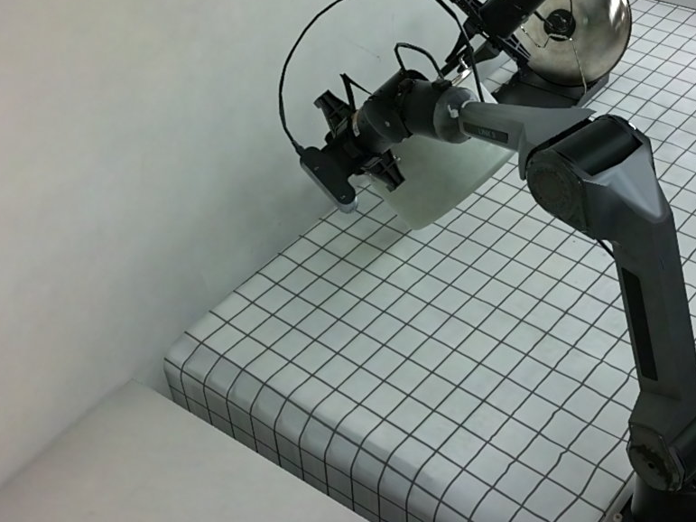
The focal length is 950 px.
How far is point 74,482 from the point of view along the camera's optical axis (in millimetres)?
1116

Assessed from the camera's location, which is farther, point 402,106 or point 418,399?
point 418,399

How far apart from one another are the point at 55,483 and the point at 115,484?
0.071m

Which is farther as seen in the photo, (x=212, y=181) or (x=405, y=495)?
(x=212, y=181)

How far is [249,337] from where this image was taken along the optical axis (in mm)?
1265

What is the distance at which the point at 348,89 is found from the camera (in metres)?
1.095

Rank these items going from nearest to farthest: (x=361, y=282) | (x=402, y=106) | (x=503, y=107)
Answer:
(x=503, y=107)
(x=402, y=106)
(x=361, y=282)

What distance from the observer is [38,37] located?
3.057 feet

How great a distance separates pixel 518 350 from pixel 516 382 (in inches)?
2.08

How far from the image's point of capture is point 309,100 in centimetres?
131.2

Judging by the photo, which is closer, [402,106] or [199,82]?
[402,106]

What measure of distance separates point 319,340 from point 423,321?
5.55 inches

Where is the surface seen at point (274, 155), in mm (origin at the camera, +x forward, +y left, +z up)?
(1296, 99, 143)

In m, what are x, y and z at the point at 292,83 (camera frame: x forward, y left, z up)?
(1.268, 0.075, 0.237)

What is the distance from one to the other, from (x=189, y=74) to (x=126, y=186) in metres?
0.149

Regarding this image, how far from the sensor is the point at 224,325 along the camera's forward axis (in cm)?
128.5

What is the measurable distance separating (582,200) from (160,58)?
52.4 centimetres

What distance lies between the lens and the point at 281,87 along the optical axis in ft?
3.577

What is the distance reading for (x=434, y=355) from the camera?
1.212 meters

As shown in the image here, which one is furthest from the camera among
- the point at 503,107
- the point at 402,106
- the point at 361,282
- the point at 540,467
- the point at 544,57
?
the point at 544,57

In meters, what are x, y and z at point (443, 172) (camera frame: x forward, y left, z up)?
(1.221, -0.124, 0.115)

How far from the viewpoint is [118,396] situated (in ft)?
3.970

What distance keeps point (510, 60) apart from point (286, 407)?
87.5 centimetres
